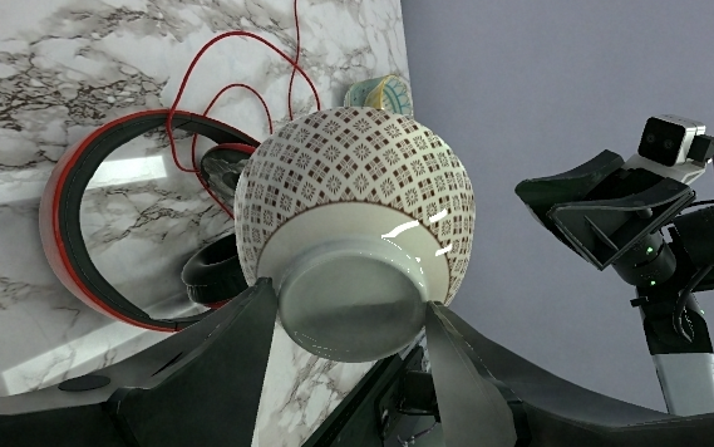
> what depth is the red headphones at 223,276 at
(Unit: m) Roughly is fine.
0.30 m
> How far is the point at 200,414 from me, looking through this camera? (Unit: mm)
82 mm
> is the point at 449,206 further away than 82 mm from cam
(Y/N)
Y
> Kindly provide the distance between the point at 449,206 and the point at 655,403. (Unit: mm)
947 mm
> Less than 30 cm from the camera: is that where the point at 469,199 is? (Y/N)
Y
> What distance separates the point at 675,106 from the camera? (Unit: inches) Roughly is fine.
27 in
